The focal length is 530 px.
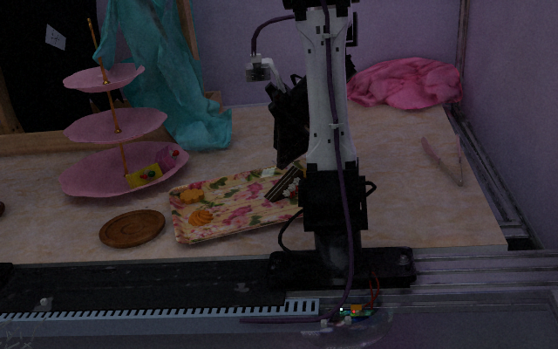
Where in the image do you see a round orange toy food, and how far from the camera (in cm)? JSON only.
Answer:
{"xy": [202, 216], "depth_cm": 89.0}

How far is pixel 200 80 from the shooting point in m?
1.261

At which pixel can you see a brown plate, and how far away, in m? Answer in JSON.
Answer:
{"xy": [139, 221], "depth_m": 0.918}

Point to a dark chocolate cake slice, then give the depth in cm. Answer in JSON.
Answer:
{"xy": [276, 194], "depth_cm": 93.7}

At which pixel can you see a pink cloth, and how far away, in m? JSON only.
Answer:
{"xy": [401, 75], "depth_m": 1.316}

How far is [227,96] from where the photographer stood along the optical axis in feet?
4.863

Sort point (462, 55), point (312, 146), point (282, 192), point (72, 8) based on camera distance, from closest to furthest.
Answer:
point (312, 146) < point (282, 192) < point (72, 8) < point (462, 55)

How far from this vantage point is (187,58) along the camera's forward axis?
1184mm

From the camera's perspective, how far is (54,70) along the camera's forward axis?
1295 millimetres

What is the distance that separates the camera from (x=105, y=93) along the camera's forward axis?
120.8cm

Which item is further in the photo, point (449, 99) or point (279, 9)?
point (279, 9)

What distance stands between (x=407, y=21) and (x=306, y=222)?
84.5cm

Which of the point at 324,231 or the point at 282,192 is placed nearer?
the point at 324,231

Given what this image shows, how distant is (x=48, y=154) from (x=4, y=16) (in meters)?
0.355

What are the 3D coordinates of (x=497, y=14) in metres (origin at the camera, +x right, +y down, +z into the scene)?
(0.436, -0.320, 1.058)

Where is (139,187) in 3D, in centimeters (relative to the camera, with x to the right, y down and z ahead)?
(-26.3, 2.4, 100.1)

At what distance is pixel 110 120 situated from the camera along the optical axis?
112.4 centimetres

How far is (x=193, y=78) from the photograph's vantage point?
46.67 inches

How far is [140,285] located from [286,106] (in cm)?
36.6

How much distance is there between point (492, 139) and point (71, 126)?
34.26 inches

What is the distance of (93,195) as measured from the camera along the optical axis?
99.9 centimetres
